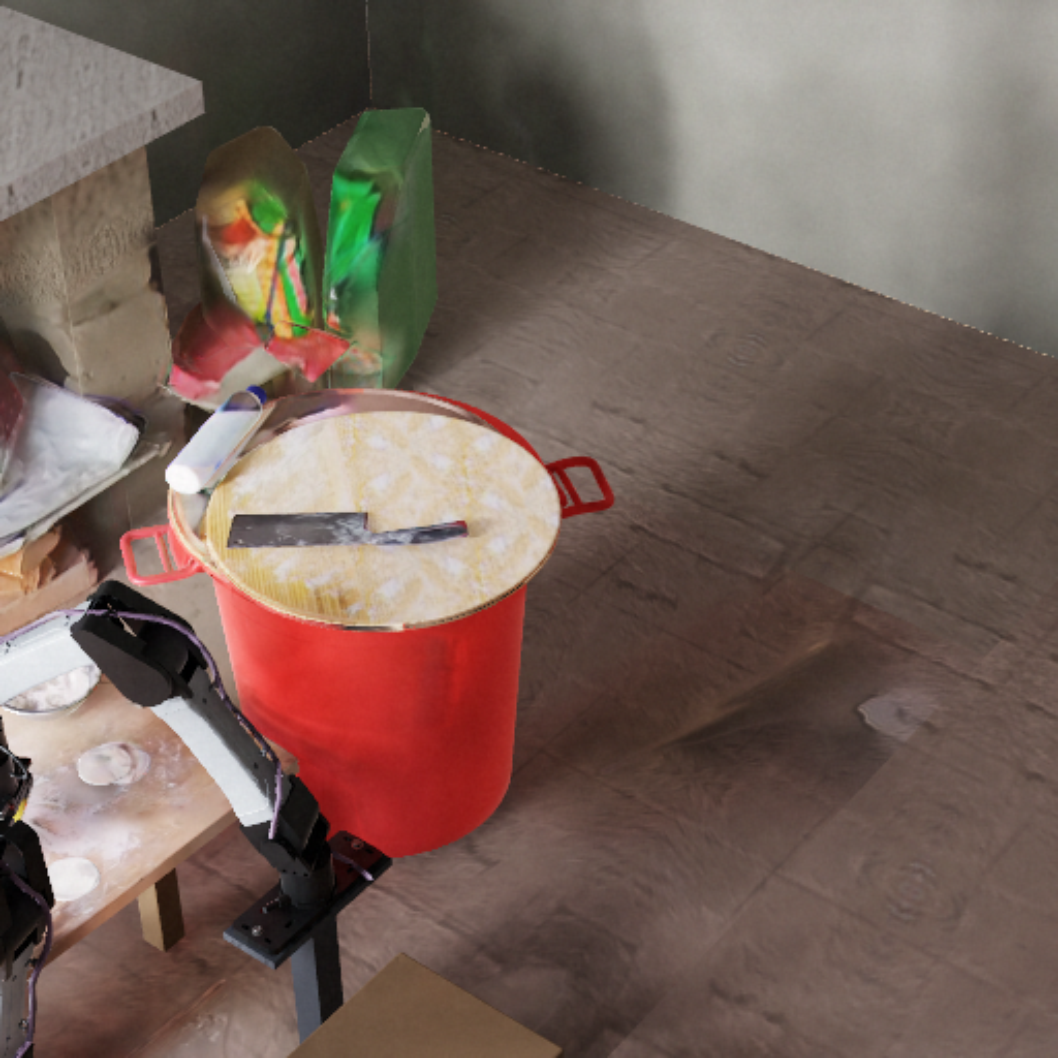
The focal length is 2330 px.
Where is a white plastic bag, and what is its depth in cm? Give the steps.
Position in the image: (44, 463)
Edges: (8, 445), (128, 455)
Size in the image = sqrt((128 - 8)^2 + (455 - 445)^2) = 120 px
Real size ≈ 18.2 cm
Depth = focal length * real size / size in the image = 2330 * 18.2 / 120 = 353.4 cm
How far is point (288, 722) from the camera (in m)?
3.062
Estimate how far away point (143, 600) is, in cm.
259.1
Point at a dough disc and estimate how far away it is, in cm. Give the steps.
Position in the image: (98, 763)
Edges: (78, 765), (131, 765)
Size in the image = 131 - 78 = 53 px
Real size ≈ 6.7 cm
Depth = focal length * real size / size in the image = 2330 * 6.7 / 53 = 294.5 cm
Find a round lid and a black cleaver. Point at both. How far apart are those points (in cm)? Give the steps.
Round lid: at (424, 449), depth ≈ 307.3 cm
Black cleaver: at (329, 530), depth ≈ 292.7 cm
Difference in the image plane ≈ 15.5 cm
Depth difference = 307.3 - 292.7 = 14.6 cm
Straight-line distance = sqrt(difference in the image plane^2 + depth difference^2) = sqrt(15.5^2 + 14.6^2) = 21.3 cm
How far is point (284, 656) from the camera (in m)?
2.975
